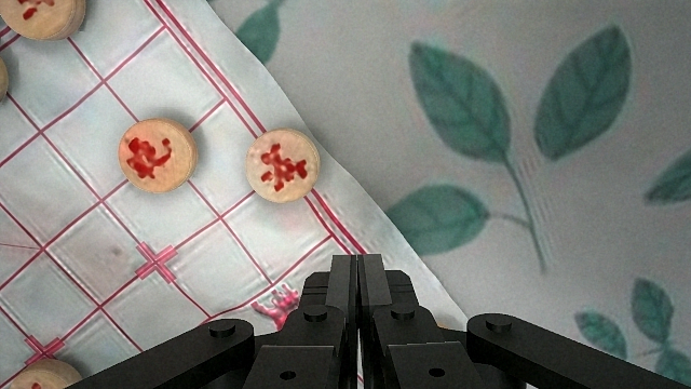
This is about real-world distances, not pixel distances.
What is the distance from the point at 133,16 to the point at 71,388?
13.0cm

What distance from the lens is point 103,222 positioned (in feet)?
0.64

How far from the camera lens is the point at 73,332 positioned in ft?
0.68

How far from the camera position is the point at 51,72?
18.5cm

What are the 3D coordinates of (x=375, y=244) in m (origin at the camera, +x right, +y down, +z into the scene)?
(0.011, 0.018, 0.197)

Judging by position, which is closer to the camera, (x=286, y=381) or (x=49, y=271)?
(x=286, y=381)

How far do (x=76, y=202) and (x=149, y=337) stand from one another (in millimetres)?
57

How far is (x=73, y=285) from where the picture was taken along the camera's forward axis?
20.1cm

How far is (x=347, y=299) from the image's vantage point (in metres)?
0.12

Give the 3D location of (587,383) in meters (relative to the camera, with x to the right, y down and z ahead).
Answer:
(0.038, 0.030, 0.087)

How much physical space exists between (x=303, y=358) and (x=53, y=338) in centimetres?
15.9

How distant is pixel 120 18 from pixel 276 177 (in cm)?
7.3

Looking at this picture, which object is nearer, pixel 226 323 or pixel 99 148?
pixel 226 323

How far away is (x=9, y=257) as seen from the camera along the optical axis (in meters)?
0.20

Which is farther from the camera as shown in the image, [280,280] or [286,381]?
[280,280]

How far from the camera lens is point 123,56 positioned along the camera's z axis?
0.602 ft

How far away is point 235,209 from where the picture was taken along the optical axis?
0.20m
